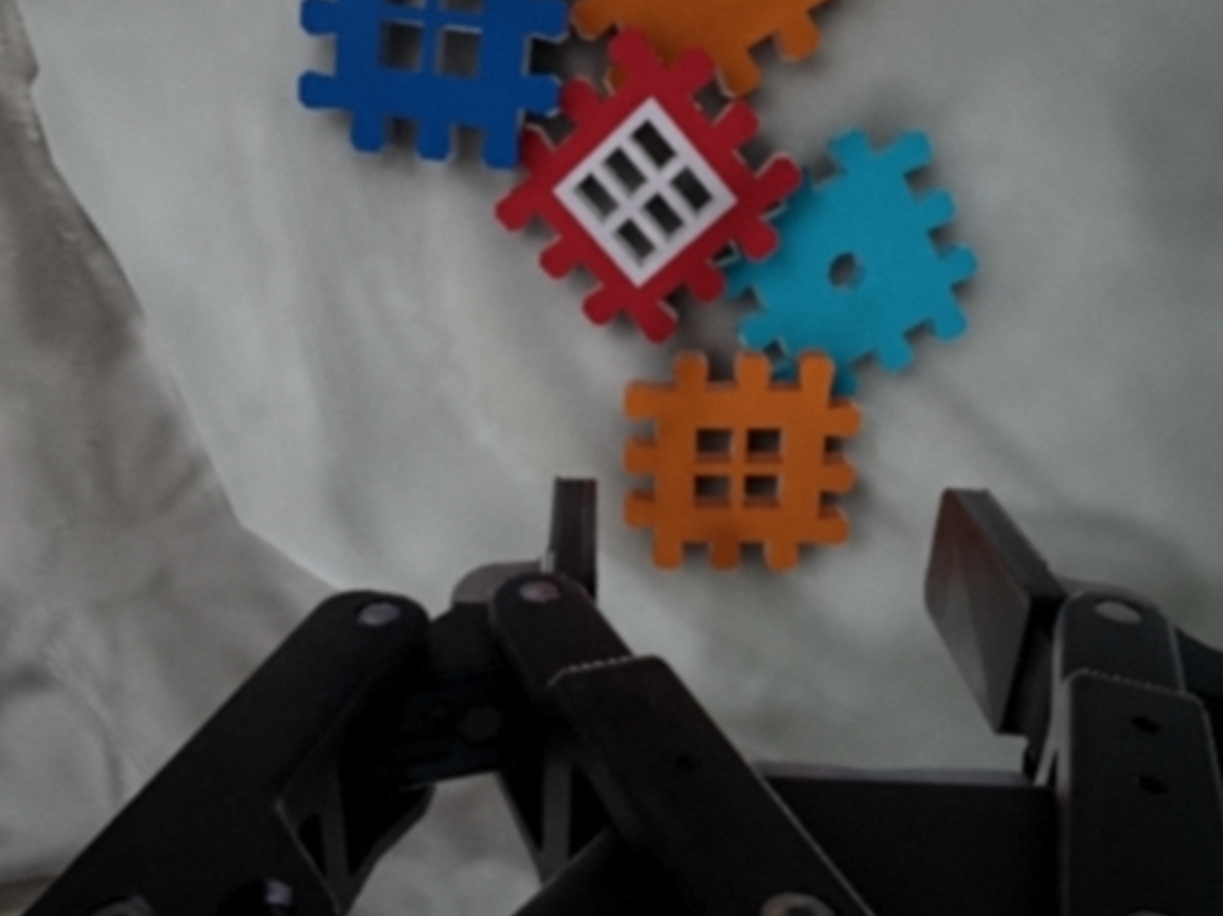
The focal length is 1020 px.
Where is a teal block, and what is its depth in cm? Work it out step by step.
Pixel: (820, 317)
Edge pixels: (735, 324), (954, 203)
Apparent size = √((954 − 735)² + (324 − 203)²) = 250 px
Physical size ≈ 4.8 cm
Depth = focal length × physical size / apparent size = 1020 × 4.8 / 250 = 19.6 cm
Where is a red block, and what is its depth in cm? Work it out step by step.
Pixel: (704, 276)
Edge pixels: (548, 275), (742, 99)
Apparent size = √((742 − 548)² + (275 − 99)²) = 262 px
Physical size ≈ 4.8 cm
Depth = focal length × physical size / apparent size = 1020 × 4.8 / 262 = 18.7 cm
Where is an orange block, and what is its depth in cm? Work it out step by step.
Pixel: (685, 414)
Edge pixels: (624, 459), (850, 459)
Apparent size = 850 − 624 = 226 px
Physical size ≈ 4.7 cm
Depth = focal length × physical size / apparent size = 1020 × 4.7 / 226 = 21.2 cm
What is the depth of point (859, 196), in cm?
20.0
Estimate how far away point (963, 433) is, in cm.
22.6
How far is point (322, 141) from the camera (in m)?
0.196
